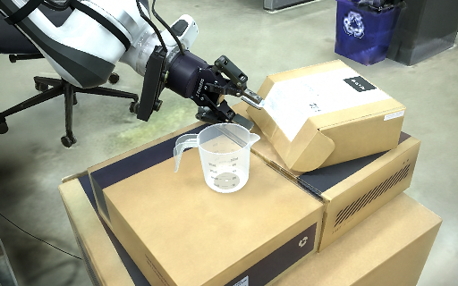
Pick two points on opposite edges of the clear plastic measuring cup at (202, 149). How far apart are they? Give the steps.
Real span ≈ 11.7 cm
Edges: (176, 142), (249, 164)
Apparent span = √((249 - 176)² + (164 - 142)²) = 76 px
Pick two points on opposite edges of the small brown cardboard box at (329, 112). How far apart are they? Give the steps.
Real span ≈ 22.5 cm
Edges: (261, 130), (390, 96)
Apparent span = √((390 - 261)² + (130 - 96)²) = 133 px
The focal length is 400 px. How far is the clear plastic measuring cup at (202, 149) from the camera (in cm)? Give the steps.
Distance from the camera = focal length × real span / apparent span = 400 × 11.7 / 76 = 61.6 cm
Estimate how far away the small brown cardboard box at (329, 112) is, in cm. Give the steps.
Distance from the camera = focal length × real span / apparent span = 400 × 22.5 / 133 = 67.7 cm
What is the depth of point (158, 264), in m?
0.52
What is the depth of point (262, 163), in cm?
68.2
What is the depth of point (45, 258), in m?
1.40
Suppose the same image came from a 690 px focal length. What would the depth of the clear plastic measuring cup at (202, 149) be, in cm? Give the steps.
Distance from the camera = focal length × real span / apparent span = 690 × 11.7 / 76 = 106.2 cm
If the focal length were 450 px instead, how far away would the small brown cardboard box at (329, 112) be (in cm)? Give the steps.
Distance from the camera = focal length × real span / apparent span = 450 × 22.5 / 133 = 76.1 cm
